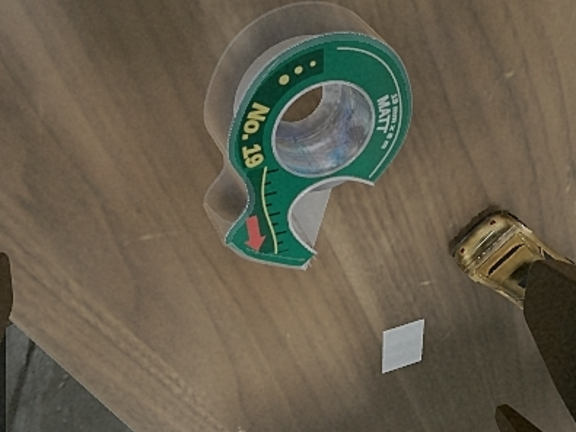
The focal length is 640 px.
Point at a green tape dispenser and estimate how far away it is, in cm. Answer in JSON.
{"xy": [266, 165], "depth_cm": 18.2}
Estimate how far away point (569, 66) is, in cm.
22.2
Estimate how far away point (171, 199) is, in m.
0.209
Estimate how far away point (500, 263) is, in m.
0.246
